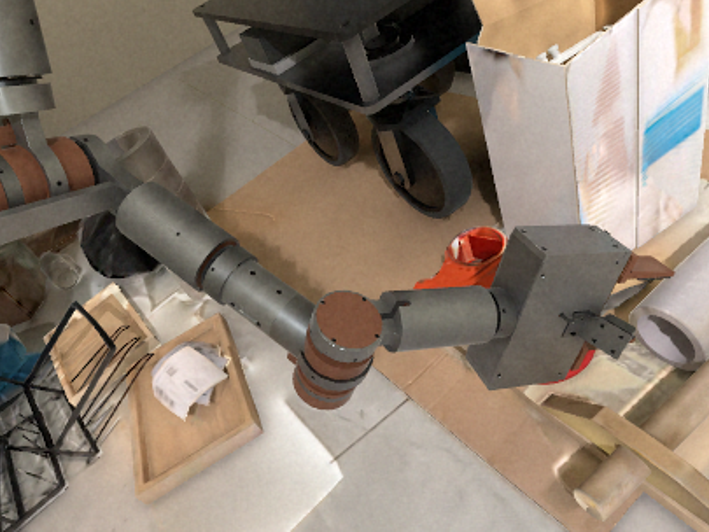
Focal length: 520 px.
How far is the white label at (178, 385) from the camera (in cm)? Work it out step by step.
Real span ≈ 8.9 cm
Edges: (161, 403), (206, 357)
Span in pixels = √((206 - 161)² + (403 - 357)²) = 64 px
Distance from the camera = focal length × real span / span in pixels = 520 × 8.9 / 64 = 72.3 cm
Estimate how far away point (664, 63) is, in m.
0.519
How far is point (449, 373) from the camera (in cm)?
65.0
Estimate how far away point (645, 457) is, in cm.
42.6
